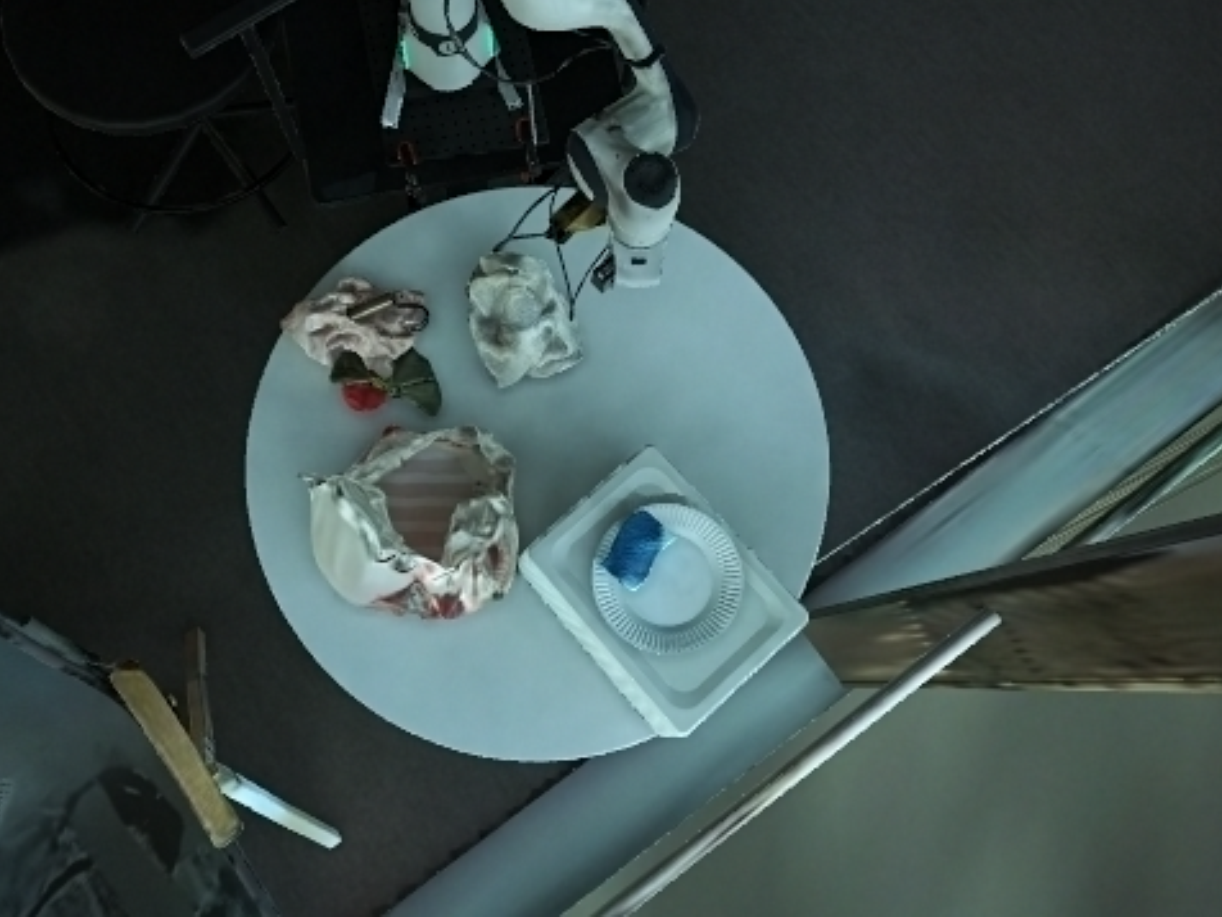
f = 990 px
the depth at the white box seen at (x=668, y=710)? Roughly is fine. 1.4 m
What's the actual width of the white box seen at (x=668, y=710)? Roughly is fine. 0.4 m
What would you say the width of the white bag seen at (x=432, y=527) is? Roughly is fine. 0.3 m
